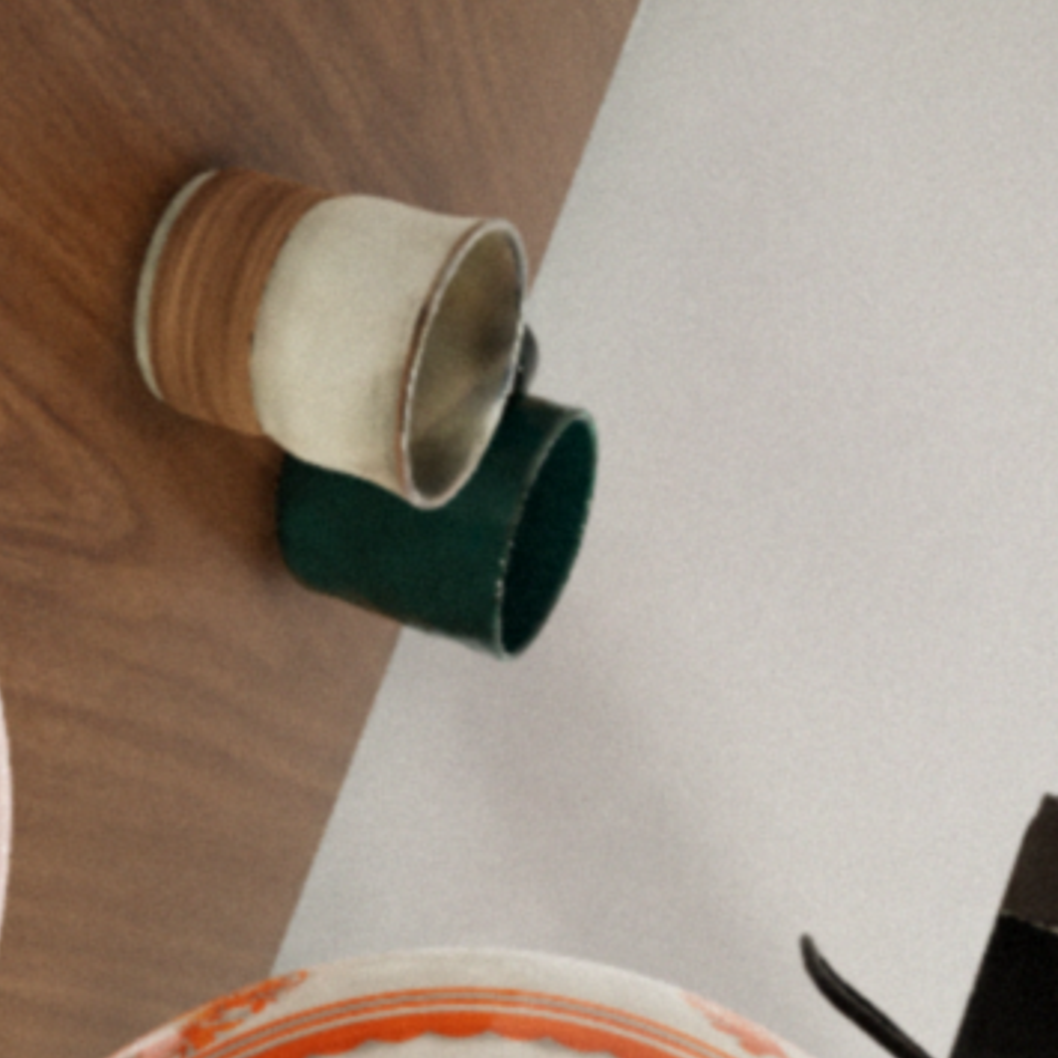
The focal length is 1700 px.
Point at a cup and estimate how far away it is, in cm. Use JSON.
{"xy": [293, 305], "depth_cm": 42.7}
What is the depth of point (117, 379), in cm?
45.3
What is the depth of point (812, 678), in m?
0.756
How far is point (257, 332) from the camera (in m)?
0.434
